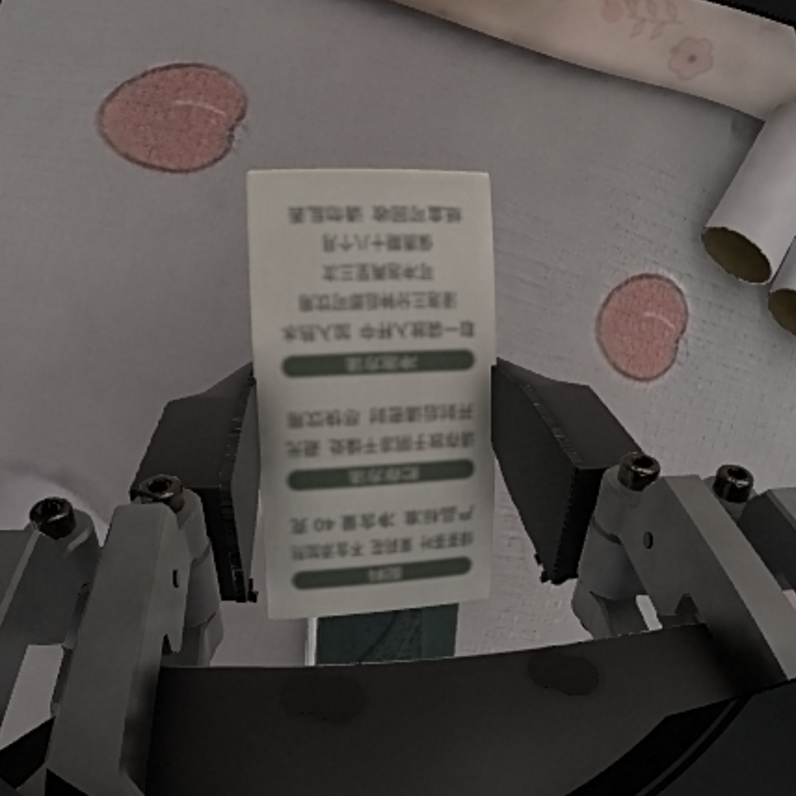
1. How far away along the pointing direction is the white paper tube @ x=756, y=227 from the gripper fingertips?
About 12.6 cm.
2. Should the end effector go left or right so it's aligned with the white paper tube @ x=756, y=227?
The white paper tube @ x=756, y=227? right.
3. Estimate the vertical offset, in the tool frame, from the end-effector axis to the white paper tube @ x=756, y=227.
It's 2.4 cm up.
